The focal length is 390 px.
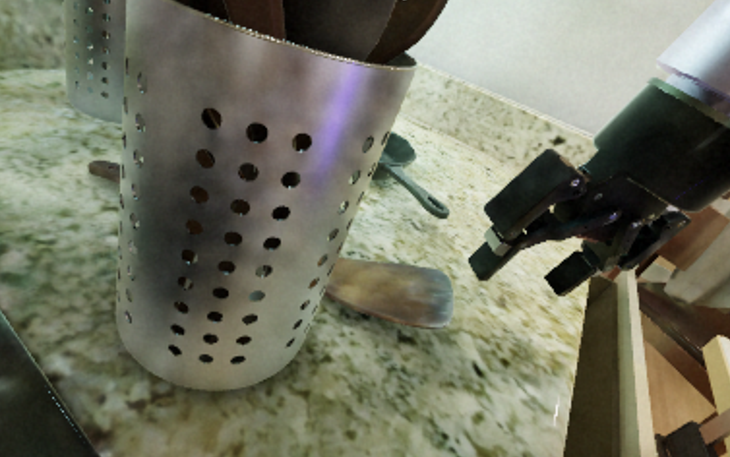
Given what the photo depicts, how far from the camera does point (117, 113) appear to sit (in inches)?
14.59

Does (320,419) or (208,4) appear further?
(320,419)

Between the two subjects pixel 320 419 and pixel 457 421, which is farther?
pixel 457 421

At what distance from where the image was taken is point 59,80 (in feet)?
1.35

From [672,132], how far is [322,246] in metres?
0.21

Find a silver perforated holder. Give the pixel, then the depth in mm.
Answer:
[258, 332], 182 mm

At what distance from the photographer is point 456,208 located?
1.687 ft

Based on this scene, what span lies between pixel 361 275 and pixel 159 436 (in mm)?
175

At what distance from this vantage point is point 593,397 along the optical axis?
493 mm

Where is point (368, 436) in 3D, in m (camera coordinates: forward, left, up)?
(0.219, 0.001, -0.111)

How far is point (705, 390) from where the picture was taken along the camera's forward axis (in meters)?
1.23

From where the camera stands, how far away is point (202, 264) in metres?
0.15

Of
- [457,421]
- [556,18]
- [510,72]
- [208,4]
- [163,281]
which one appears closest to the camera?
[208,4]

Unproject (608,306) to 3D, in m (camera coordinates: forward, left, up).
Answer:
(0.635, -0.354, -0.112)

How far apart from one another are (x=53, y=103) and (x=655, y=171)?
52.3cm

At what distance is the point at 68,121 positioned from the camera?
0.35 m

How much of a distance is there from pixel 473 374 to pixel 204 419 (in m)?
0.18

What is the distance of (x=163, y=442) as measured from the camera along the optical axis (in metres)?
0.17
